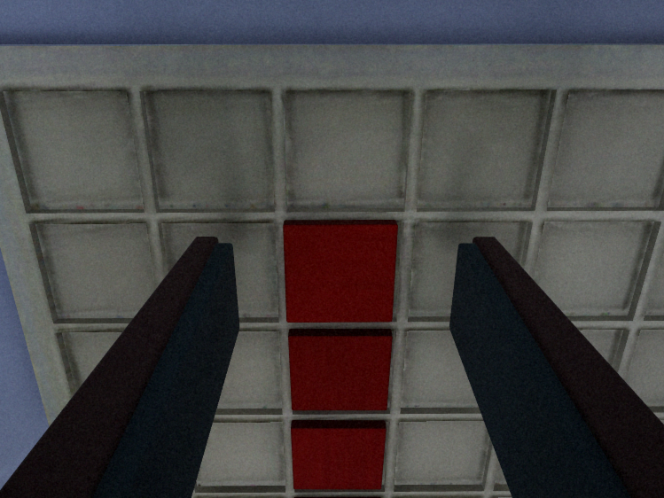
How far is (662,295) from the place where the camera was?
0.132 meters

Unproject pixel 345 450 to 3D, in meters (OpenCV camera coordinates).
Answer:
(0.004, 0.056, 0.146)

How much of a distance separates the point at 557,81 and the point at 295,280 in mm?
70

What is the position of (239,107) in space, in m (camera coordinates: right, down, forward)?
(-0.020, -0.030, 0.113)

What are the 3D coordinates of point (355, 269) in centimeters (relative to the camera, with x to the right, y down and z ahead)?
(0.6, 0.5, 12.3)

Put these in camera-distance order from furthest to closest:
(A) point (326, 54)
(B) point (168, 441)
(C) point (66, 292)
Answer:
(C) point (66, 292) → (A) point (326, 54) → (B) point (168, 441)

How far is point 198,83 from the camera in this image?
108 mm

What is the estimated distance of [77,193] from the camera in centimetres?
12.0

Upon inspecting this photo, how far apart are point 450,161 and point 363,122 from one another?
0.021 metres

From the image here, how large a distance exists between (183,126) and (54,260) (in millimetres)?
47

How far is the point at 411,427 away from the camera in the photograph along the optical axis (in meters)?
0.149

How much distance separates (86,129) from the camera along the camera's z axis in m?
0.114

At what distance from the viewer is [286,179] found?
0.119 metres

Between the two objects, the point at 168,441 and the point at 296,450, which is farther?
the point at 296,450

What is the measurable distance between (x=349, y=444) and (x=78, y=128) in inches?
4.12

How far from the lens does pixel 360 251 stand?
0.121m

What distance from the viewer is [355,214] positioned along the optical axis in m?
0.120

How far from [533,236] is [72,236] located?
108 millimetres

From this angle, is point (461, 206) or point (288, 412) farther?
point (288, 412)

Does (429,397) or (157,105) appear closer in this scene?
(157,105)

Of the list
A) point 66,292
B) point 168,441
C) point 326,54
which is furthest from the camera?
point 66,292

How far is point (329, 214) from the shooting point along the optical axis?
12.0 centimetres

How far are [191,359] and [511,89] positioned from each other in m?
0.085
